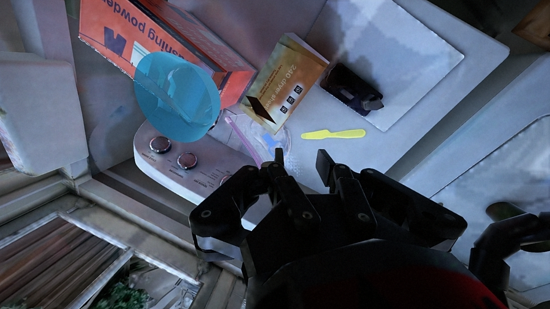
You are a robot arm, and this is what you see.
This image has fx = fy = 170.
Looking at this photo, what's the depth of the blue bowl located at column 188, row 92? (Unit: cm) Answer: It's 27.1 cm away.
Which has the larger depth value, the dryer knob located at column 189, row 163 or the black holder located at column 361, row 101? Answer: The dryer knob is further.
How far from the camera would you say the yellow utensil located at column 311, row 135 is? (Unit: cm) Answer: I'd estimate 48.3 cm.
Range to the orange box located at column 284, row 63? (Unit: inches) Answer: Somewhere near 12.0 in.
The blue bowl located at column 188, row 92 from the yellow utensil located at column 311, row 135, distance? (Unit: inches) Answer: Close to 12.9 in.
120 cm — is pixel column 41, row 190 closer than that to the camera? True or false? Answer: true
